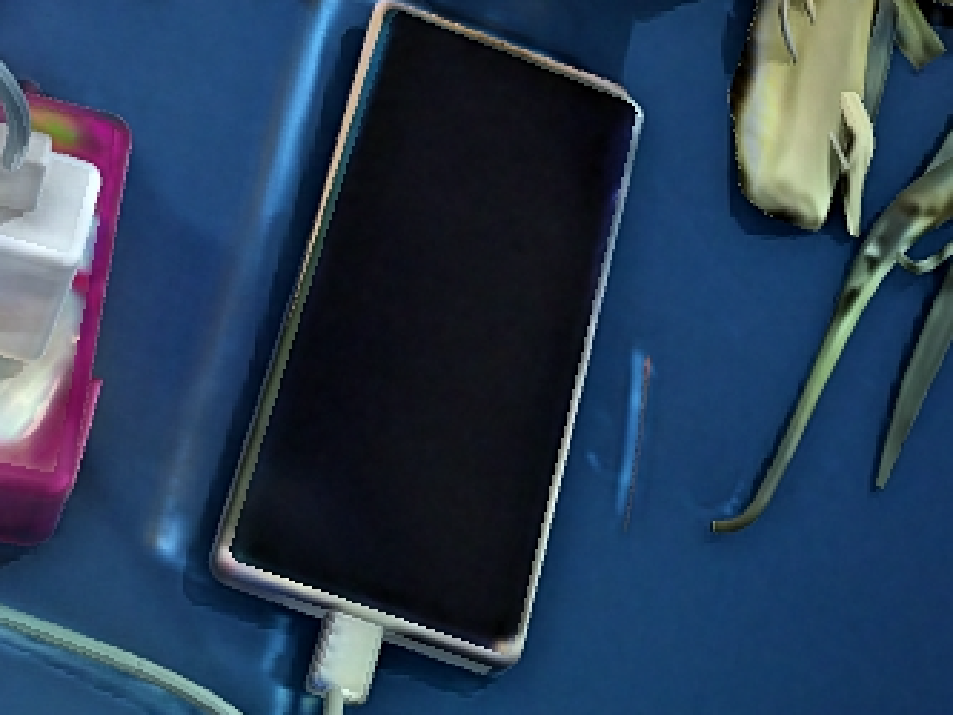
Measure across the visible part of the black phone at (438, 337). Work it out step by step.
Physical size: about 7.8 cm
Edges: (292, 294), (583, 381)
Apparent size = sqrt((583 - 292)^2 + (381 - 294)^2) = 304 px
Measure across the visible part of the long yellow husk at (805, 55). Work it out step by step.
Physical size: about 3.5 cm
Edges: (747, 38), (863, 73)
Apparent size = sqrt((863 - 747)^2 + (73 - 38)^2) = 121 px
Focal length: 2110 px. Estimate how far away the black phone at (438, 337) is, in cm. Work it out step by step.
Distance = focal length * physical size / apparent size = 2110 * 7.8 / 304 = 54.1 cm
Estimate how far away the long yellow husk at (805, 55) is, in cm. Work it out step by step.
Distance = focal length * physical size / apparent size = 2110 * 3.5 / 121 = 61.0 cm
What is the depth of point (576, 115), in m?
0.570
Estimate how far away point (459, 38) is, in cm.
56.8
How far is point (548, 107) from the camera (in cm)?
56.8
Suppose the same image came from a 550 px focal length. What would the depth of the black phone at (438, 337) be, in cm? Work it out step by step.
Distance = focal length * physical size / apparent size = 550 * 7.8 / 304 = 14.1 cm
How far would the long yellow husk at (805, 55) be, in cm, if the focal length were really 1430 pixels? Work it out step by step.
Distance = focal length * physical size / apparent size = 1430 * 3.5 / 121 = 41.4 cm
